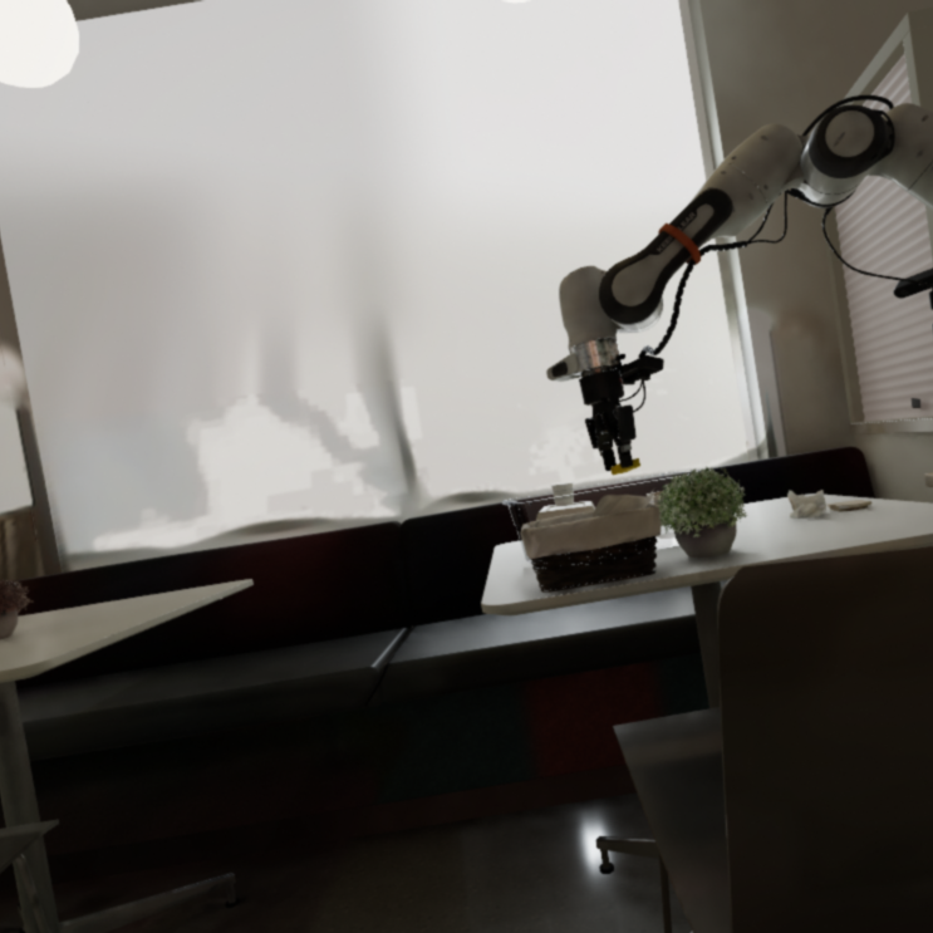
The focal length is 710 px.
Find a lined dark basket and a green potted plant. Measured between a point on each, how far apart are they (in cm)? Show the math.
Lined dark basket: pixel (549, 544), depth ≈ 91.4 cm
Green potted plant: pixel (708, 495), depth ≈ 98.4 cm
Offset in the image plane ≈ 23.2 cm
Depth offset = 98.4 - 91.4 = 7.0 cm
Straight-line distance = √(offset in the image plane² + depth offset²) = √(23.2² + 7.0²) = 24.2 cm
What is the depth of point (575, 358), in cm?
122.3
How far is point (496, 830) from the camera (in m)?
1.790
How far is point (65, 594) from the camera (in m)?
2.251
